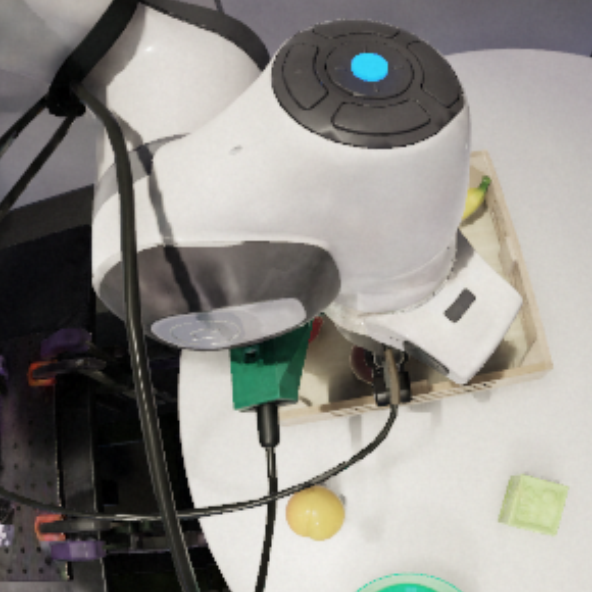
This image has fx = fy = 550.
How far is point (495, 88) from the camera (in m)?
0.727
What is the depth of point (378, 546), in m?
0.572
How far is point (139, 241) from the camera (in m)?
0.199
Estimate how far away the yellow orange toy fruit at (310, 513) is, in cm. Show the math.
True span ~ 5.9 cm
Edges: (286, 513), (344, 513)
Span in pixels = 344 - 286 = 58 px
Depth = focal length * true span / span in pixels = 550 * 5.9 / 58 = 55.9 cm
